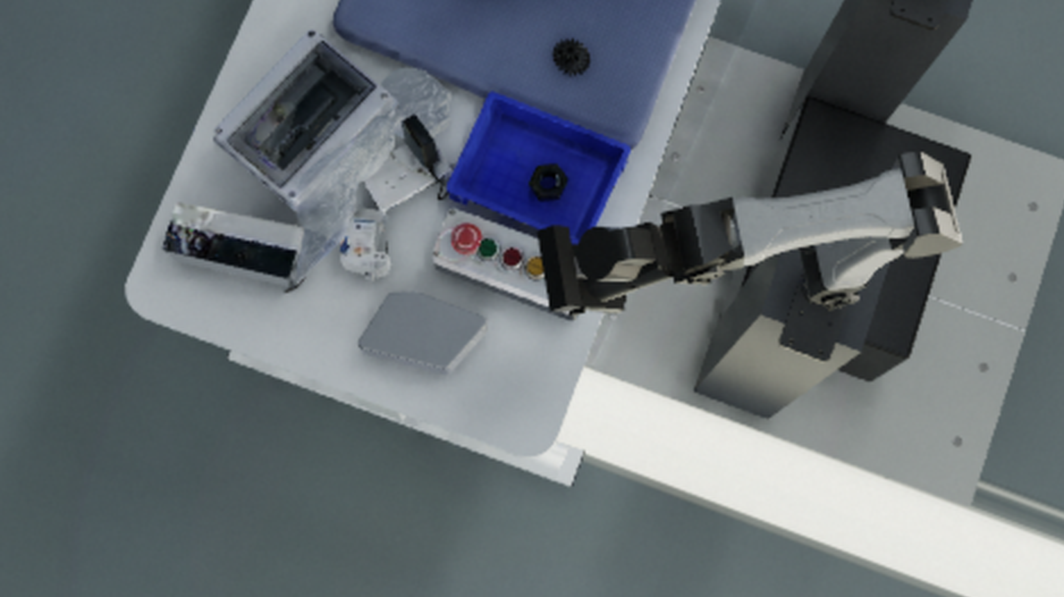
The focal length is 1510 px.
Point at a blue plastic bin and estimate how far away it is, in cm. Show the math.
Pixel: (486, 169)
Endpoints: (465, 143), (607, 199)
Span in the image = √((607 - 465)² + (199 - 143)²) = 153 px
True span ≈ 20.1 cm
Distance = focal length × true span / span in the image = 1510 × 20.1 / 153 = 198.4 cm
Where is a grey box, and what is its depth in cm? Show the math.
Pixel: (445, 332)
Endpoints: (372, 318), (476, 344)
Span in the image = √((476 - 372)² + (344 - 318)²) = 107 px
True span ≈ 13.8 cm
Distance = focal length × true span / span in the image = 1510 × 13.8 / 107 = 194.7 cm
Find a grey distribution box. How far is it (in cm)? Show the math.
Pixel: (277, 139)
Endpoints: (252, 174), (355, 66)
Span in the image = √((355 - 252)² + (174 - 66)²) = 149 px
True span ≈ 19.3 cm
Distance = focal length × true span / span in the image = 1510 × 19.3 / 149 = 195.6 cm
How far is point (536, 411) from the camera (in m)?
1.952
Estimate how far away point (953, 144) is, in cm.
281.4
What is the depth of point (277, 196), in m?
1.946
